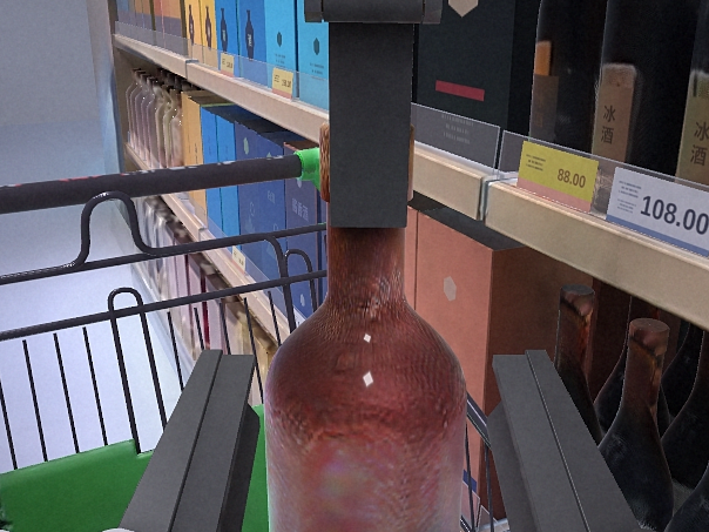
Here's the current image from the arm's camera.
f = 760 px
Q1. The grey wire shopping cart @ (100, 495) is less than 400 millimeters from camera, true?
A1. No.

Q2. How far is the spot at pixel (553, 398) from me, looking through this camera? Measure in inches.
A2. Roughly 6.2 inches.

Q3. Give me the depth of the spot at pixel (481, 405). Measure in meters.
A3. Roughly 0.771 meters.

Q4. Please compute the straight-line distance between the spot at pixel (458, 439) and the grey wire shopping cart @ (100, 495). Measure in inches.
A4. Roughly 19.5 inches.

